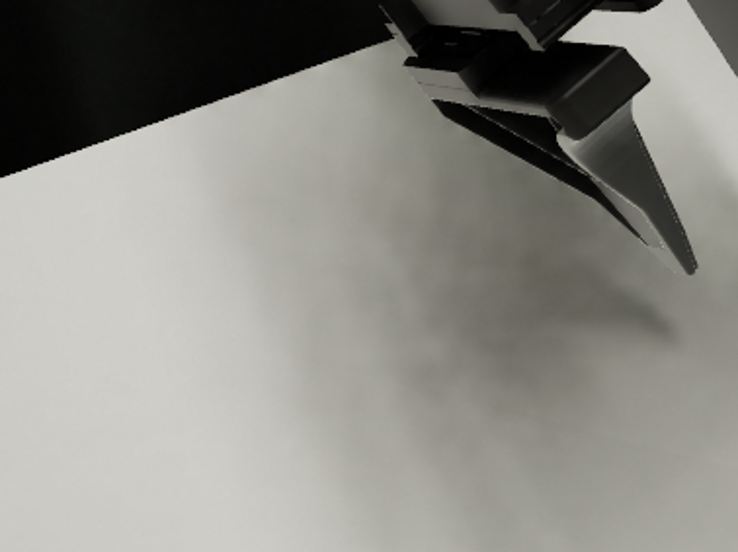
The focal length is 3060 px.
the point at x=475, y=229 camera depth: 32 inches
the point at x=264, y=377 z-depth: 31 inches
camera depth of the point at x=453, y=367: 31 inches
depth at the point at x=539, y=545: 29 inches
the point at x=284, y=377 distance from lens: 31 inches
measured depth of the point at x=369, y=295: 32 inches
depth reading for the point at x=500, y=182: 32 inches
